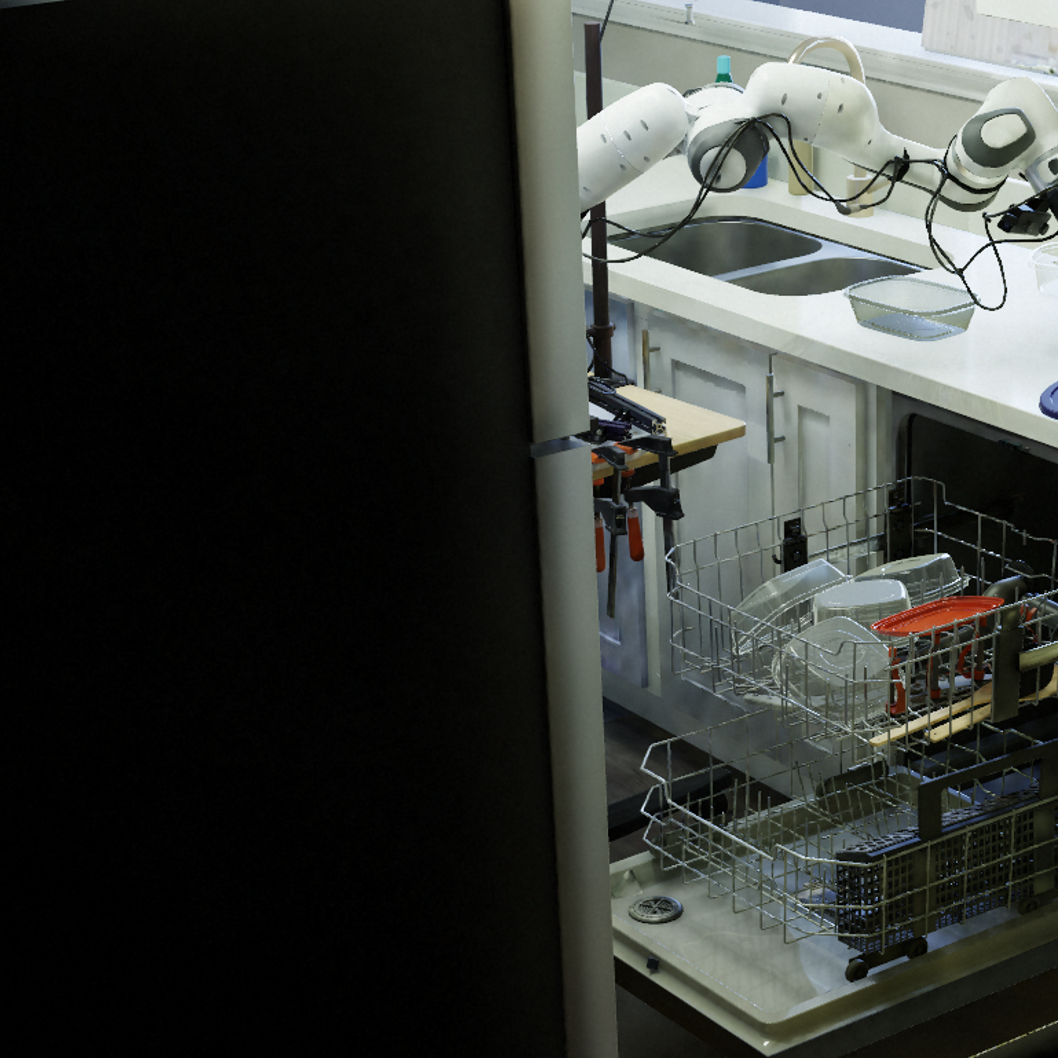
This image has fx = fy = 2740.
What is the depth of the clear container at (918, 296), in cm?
437.1
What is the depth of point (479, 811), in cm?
332.9
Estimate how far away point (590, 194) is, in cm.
410.3
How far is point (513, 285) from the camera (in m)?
3.117
